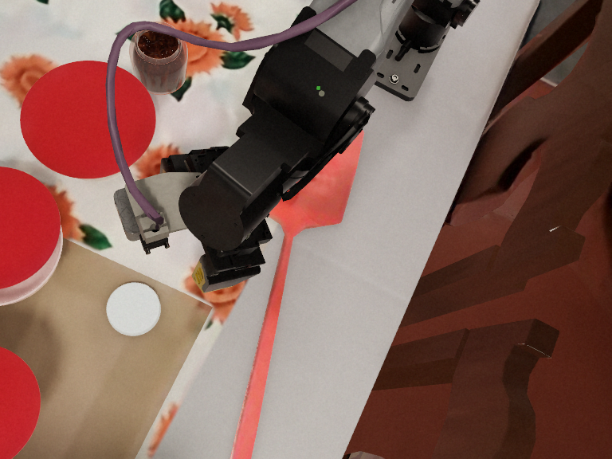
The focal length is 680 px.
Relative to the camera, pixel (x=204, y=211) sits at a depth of 19in.
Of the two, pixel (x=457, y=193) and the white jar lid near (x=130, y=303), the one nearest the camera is the white jar lid near (x=130, y=303).
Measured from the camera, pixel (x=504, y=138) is 33in away.
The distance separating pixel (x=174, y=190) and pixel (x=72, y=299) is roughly 9in.
